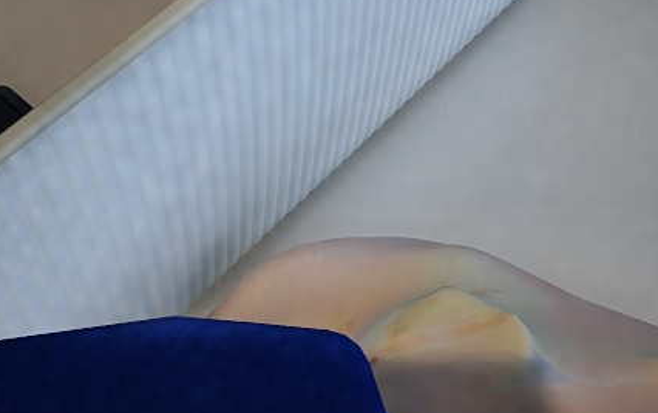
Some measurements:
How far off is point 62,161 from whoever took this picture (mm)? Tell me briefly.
It's about 282 mm away.
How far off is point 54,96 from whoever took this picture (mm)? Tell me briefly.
It's about 265 mm away.
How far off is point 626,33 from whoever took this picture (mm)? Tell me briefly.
It's about 479 mm away.
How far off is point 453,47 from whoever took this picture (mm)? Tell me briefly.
It's about 461 mm away.
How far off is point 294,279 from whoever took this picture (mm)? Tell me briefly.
It's about 355 mm away.
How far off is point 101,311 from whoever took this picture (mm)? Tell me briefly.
It's about 350 mm away.
